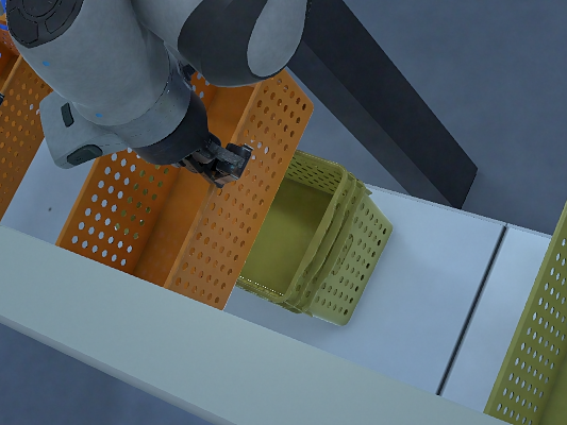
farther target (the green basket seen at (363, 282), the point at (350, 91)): the point at (350, 91)
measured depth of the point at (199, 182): 1.29 m
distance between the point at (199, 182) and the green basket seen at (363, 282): 0.23 m
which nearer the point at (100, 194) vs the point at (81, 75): the point at (81, 75)
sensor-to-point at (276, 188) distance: 1.22 m
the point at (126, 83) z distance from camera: 0.88 m
